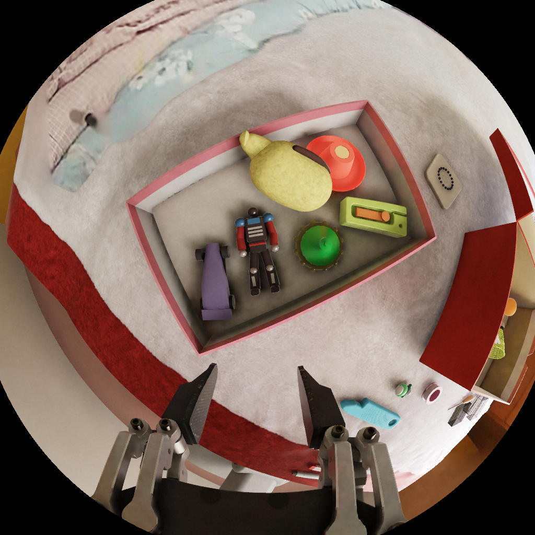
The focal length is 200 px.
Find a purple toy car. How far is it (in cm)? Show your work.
Location: (222, 304)
Opposite edges: (211, 243), (219, 319)
Apparent size = √((219 - 211)² + (319 - 243)²) = 76 px
Physical size ≈ 7.1 cm
Depth = focal length · physical size / apparent size = 200 · 7.1 / 76 = 18.7 cm
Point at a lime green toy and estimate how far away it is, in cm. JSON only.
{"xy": [365, 216], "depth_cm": 16.9}
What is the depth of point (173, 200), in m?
0.189
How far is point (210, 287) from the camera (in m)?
0.176
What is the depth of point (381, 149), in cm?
16.6
